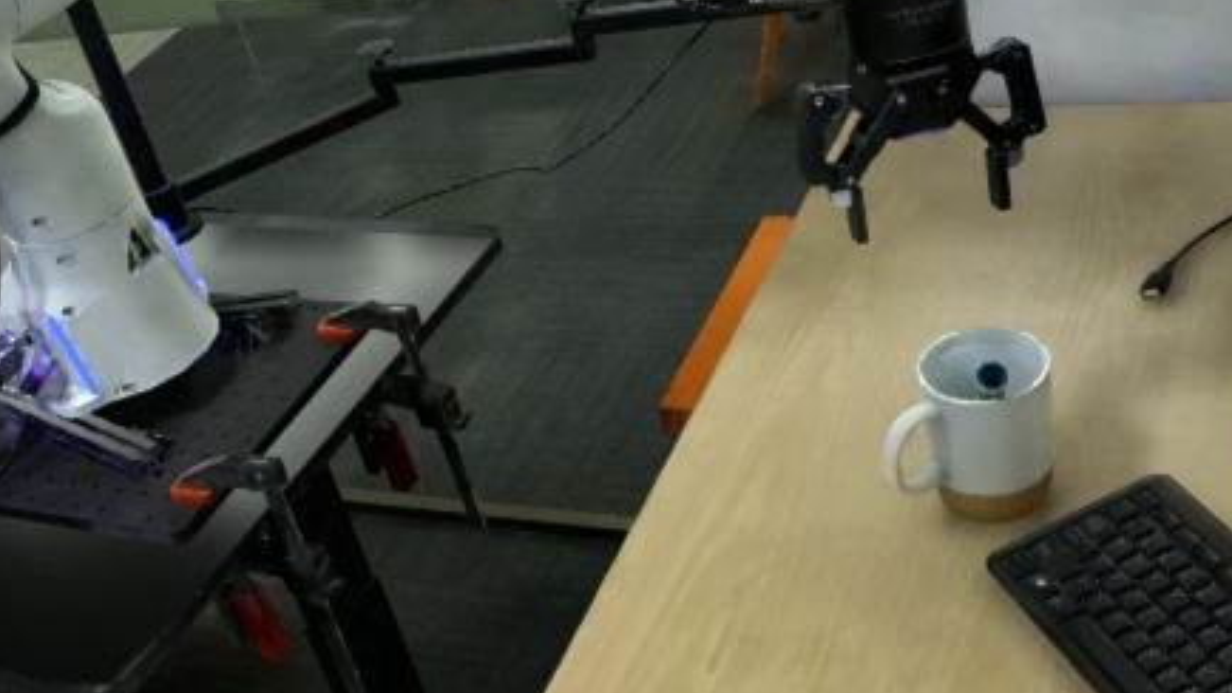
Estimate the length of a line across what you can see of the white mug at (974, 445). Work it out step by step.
Physical span ≈ 13.5 cm
Opposite edges: (948, 510), (1021, 331)
Span in pixels = √((1021 - 948)² + (510 - 331)²) = 193 px
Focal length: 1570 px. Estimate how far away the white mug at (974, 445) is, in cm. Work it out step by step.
Distance from the camera = focal length · physical span / span in pixels = 1570 · 13.5 / 193 = 109.8 cm
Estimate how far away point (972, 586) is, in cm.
106.2
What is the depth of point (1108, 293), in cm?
128.6
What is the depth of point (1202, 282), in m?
1.268
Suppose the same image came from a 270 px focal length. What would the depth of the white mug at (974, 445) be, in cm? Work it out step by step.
Distance from the camera = focal length · physical span / span in pixels = 270 · 13.5 / 193 = 18.9 cm
